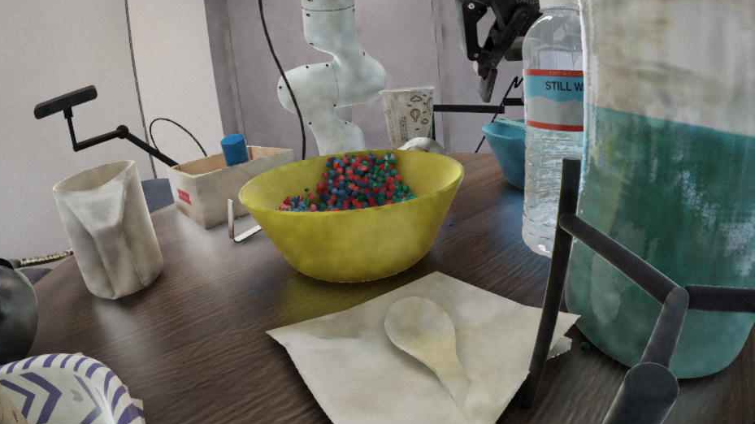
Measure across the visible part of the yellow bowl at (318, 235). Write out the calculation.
Physical span: about 12.8 cm
Edge pixels: (261, 228), (450, 204)
Span in the image = sqrt((450 - 261)^2 + (228 - 204)^2) = 191 px
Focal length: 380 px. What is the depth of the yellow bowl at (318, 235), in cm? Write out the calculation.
Distance = focal length * physical span / span in the image = 380 * 12.8 / 191 = 25.5 cm
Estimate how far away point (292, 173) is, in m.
0.36
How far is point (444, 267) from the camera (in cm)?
27.6
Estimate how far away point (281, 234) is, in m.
0.25
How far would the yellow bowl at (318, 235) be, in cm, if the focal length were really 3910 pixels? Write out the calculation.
Distance = focal length * physical span / span in the image = 3910 * 12.8 / 191 = 262.0 cm
